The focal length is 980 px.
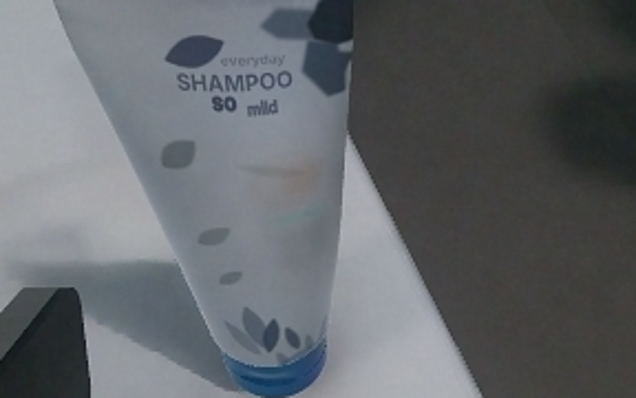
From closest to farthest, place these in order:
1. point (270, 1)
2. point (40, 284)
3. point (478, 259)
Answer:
point (270, 1) < point (40, 284) < point (478, 259)

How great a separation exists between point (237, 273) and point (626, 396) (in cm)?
96.3

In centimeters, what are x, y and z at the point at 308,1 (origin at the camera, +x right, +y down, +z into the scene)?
(-0.2, -3.9, 19.9)

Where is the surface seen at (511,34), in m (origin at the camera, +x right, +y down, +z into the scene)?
(0.292, -0.249, 1.484)

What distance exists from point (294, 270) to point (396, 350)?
7.5 centimetres

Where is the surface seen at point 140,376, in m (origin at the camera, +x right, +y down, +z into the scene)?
(-0.056, 0.056, 0.315)

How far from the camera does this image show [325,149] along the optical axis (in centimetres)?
22.6

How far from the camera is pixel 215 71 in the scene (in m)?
0.208

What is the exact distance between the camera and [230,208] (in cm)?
23.3

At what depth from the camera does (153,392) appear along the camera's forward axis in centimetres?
31.1

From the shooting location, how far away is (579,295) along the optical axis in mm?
1199

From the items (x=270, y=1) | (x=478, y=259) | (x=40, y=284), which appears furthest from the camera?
(x=478, y=259)

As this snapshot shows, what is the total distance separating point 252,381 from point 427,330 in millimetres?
60

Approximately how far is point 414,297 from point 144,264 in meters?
0.093

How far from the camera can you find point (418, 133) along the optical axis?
1371 mm

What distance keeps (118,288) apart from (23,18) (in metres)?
0.142

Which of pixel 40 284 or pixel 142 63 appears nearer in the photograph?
pixel 142 63

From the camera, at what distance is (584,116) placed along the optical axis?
137.8 centimetres

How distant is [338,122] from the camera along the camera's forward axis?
8.78 inches

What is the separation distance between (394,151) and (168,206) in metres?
1.125

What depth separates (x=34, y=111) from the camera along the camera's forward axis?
15.22 inches

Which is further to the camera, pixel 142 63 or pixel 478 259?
pixel 478 259
